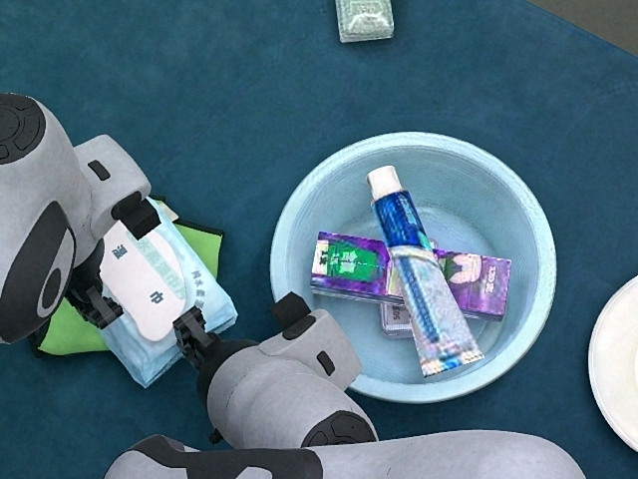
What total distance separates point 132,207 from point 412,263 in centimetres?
27.2

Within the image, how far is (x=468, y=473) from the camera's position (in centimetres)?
102.3

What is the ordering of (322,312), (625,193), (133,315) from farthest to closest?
(625,193), (133,315), (322,312)

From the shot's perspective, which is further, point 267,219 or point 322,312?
point 267,219

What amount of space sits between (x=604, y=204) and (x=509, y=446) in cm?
66.7

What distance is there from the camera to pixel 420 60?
1.713 m

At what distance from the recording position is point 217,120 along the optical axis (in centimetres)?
169.5

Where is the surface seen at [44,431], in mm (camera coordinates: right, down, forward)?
(-256, 179, 1588)

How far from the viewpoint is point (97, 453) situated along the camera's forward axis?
1.580 meters

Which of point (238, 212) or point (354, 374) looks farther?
point (238, 212)

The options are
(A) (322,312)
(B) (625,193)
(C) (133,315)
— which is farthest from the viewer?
(B) (625,193)

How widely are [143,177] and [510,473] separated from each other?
50.5 centimetres

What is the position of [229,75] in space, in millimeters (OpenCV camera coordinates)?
(-90, -165, 1712)

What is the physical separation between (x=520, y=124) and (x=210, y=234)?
0.326 metres

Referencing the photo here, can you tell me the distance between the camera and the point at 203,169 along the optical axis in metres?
1.677

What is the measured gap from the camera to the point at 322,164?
157.8cm

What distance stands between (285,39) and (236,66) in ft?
0.188

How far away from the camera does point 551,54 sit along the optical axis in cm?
171.1

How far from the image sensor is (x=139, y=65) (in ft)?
5.640

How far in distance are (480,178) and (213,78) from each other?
303 millimetres

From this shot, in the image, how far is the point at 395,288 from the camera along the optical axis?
1.553 m

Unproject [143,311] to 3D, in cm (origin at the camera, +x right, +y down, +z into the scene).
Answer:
(-16.0, 6.6, 155.3)

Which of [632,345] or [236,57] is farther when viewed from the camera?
[236,57]
